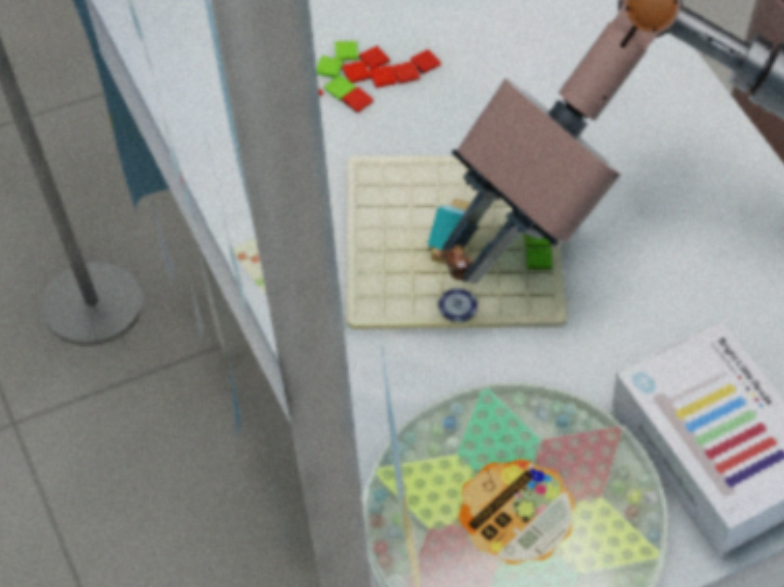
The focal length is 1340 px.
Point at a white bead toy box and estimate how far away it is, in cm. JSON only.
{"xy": [666, 405], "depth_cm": 124.7}
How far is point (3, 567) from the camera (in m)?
1.970
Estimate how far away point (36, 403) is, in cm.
210.7
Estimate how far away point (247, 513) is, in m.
2.043
